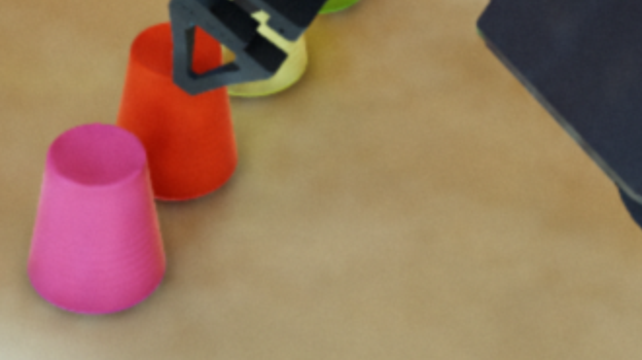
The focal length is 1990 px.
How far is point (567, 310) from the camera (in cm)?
112.9
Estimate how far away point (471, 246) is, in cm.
116.1
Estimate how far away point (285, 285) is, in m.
1.119
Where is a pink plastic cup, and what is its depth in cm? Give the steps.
Position in the image: (88, 226)
Endpoints: (96, 122), (96, 312)
Size in pixels = 312 - 122 = 190 px
True size ≈ 10.3 cm
Depth = focal length * true size / size in pixels = 1990 * 10.3 / 190 = 107.9 cm
